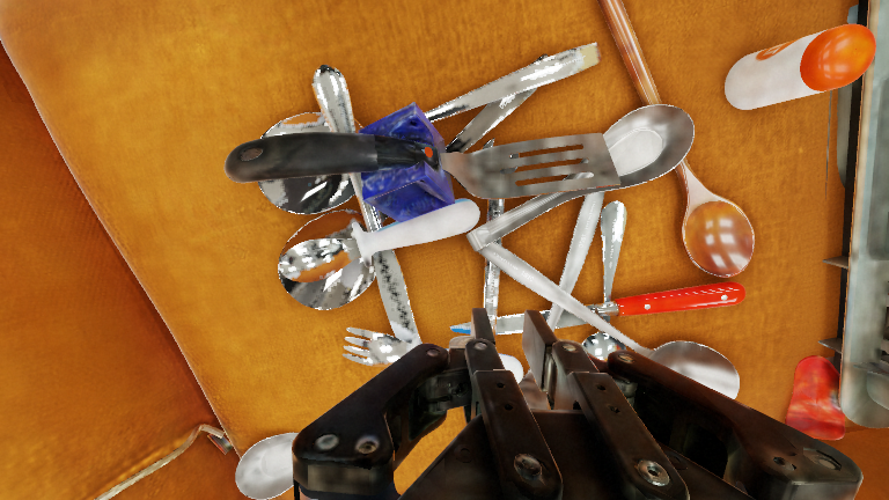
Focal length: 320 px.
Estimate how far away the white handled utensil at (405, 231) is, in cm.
20.5
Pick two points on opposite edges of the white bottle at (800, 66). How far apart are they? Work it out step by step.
True span ~ 3.2 cm
Opposite edges: (792, 40), (809, 94)
Span in pixels = sqrt((809 - 792)**2 + (94 - 40)**2) = 57 px
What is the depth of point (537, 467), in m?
0.065
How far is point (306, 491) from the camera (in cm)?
7.4
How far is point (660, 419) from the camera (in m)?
0.111
